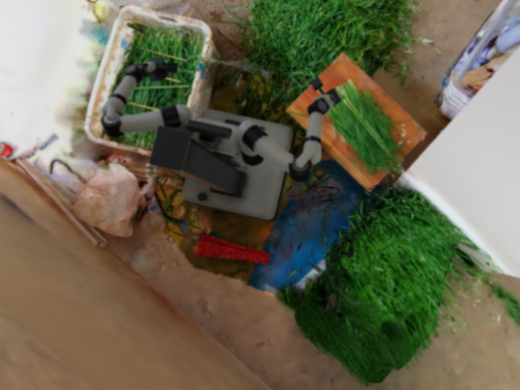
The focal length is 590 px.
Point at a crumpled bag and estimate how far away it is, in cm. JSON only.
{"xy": [117, 195], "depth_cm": 306.6}
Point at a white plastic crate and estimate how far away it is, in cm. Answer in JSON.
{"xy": [111, 61], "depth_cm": 285.7}
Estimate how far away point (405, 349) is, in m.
2.58
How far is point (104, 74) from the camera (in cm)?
282.9
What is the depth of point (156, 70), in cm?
259.0
